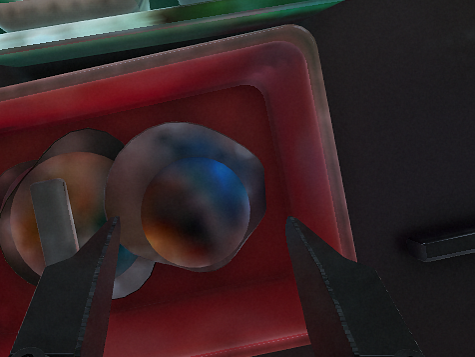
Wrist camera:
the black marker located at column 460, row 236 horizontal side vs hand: Right
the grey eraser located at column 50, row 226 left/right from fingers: Left 6 cm
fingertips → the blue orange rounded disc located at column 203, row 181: 5 cm
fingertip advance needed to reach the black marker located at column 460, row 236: 3 cm
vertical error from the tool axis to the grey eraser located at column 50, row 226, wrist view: Down 2 cm
